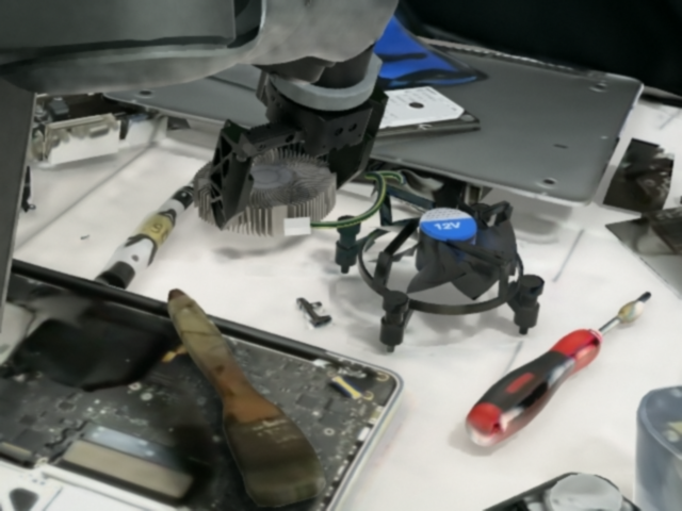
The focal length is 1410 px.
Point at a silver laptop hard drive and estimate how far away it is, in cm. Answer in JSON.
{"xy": [440, 119], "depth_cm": 94.6}
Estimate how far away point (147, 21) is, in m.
0.37
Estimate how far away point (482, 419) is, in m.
0.71
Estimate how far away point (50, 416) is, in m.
0.71
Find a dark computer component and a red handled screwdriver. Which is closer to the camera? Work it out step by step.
Dark computer component: pixel (632, 176), depth ≈ 94.1 cm
Red handled screwdriver: pixel (565, 359), depth ≈ 76.1 cm
Depths: 76.1 < 94.1
Closer to the camera: red handled screwdriver
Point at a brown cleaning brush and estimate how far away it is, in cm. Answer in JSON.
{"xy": [257, 450], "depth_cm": 68.2}
